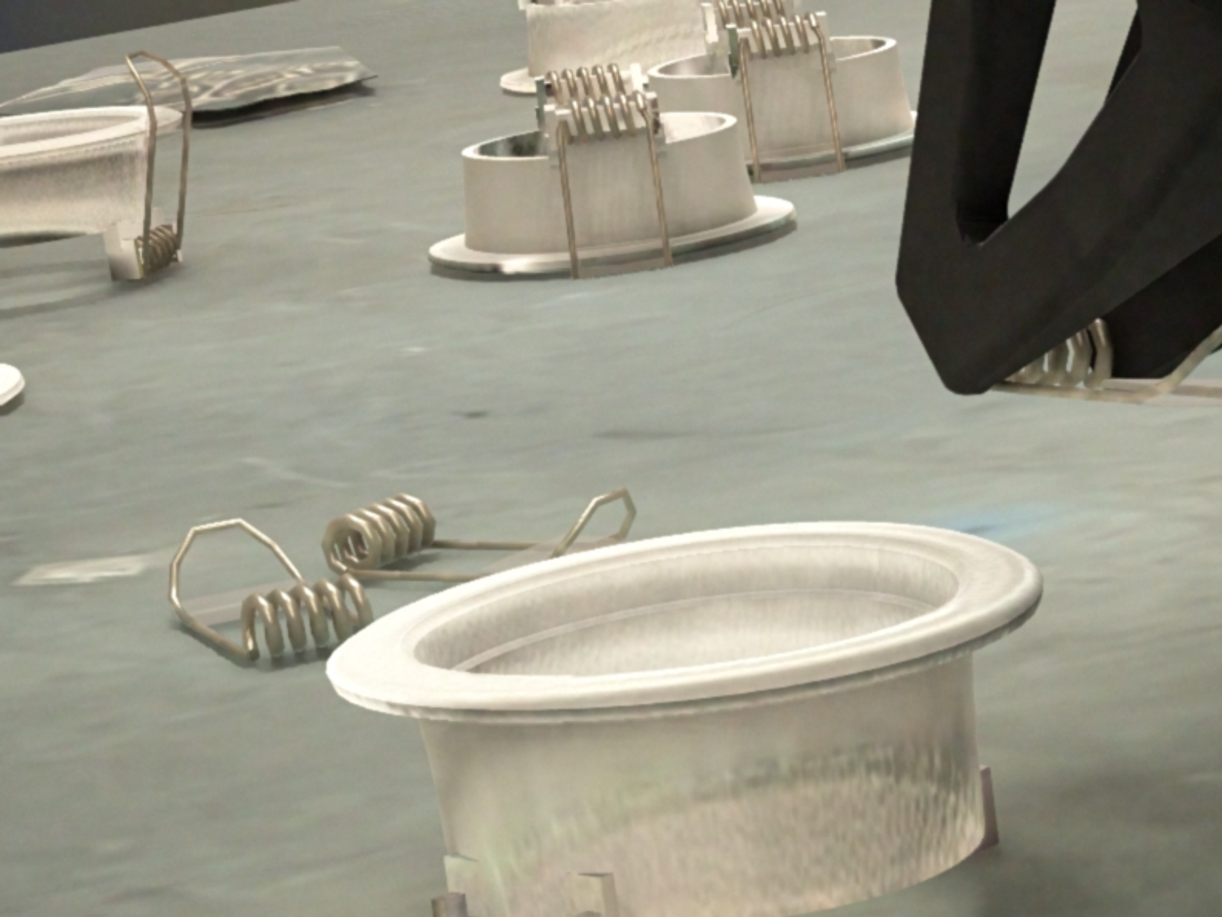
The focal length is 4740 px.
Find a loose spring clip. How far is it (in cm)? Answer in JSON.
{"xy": [1030, 379], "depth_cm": 43.7}
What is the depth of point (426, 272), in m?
0.804
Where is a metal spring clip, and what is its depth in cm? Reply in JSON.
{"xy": [356, 526], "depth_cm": 56.2}
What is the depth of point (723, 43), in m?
0.907
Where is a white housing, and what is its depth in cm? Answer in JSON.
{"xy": [668, 771], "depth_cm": 37.9}
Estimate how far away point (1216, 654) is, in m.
0.477
